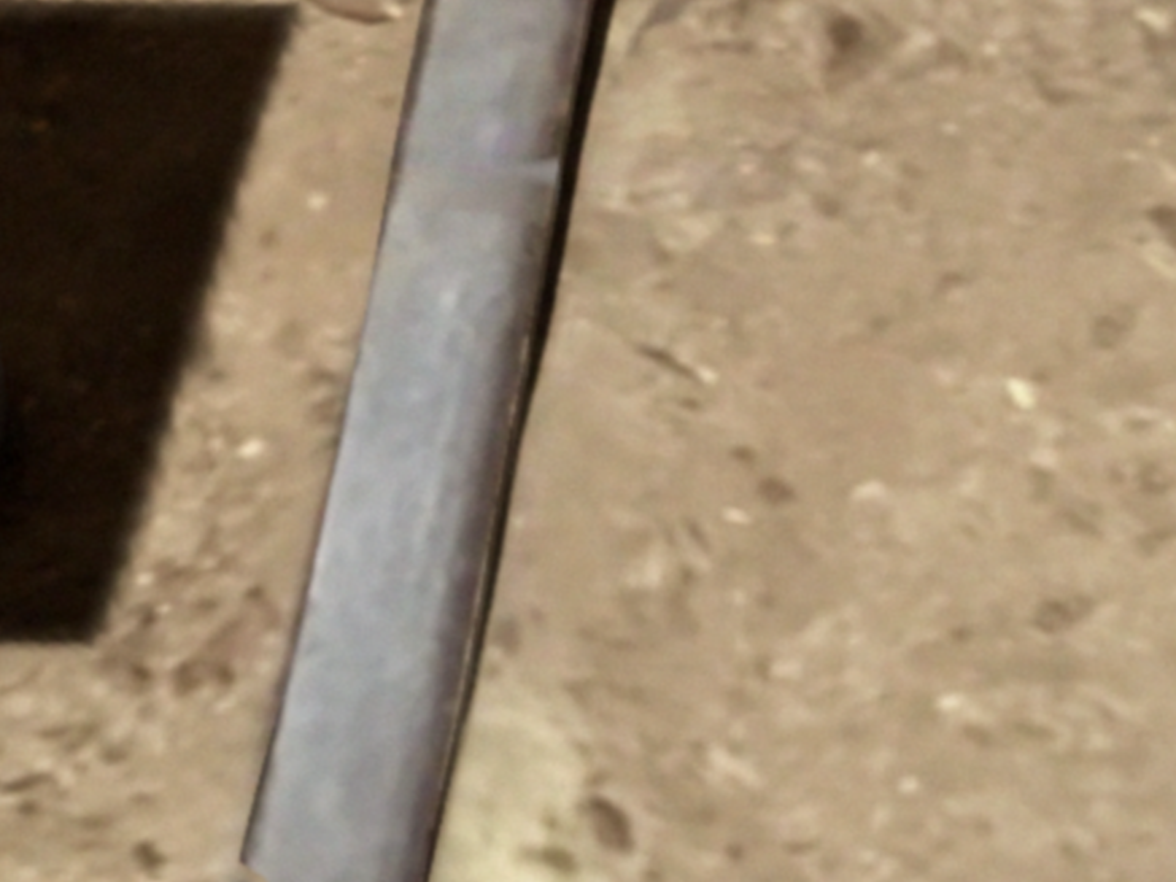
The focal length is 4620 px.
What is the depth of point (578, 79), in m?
1.280
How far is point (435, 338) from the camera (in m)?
1.195
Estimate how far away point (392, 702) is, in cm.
110.0
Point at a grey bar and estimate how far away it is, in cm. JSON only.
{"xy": [459, 176], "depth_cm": 124.2}
